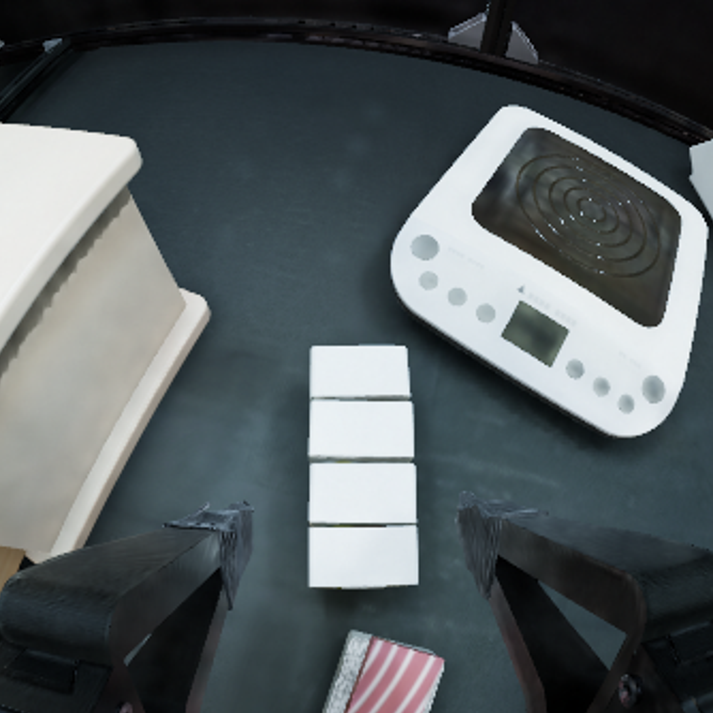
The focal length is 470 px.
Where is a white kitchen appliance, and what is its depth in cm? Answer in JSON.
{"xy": [513, 246], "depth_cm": 20.4}
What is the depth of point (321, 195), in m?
0.26
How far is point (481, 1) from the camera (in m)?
0.28
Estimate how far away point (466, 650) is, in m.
0.17
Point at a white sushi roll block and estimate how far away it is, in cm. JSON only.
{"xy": [355, 566], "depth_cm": 14.8}
